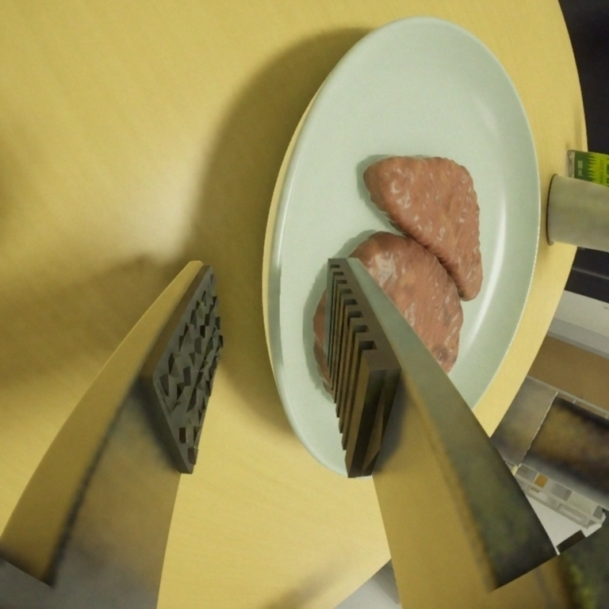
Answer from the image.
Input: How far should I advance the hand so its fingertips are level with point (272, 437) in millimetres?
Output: 23
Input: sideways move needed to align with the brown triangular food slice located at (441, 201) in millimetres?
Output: 71 right
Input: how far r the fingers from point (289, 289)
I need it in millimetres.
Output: 28
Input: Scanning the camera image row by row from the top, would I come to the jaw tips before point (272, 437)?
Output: yes
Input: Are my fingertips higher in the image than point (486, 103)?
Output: no
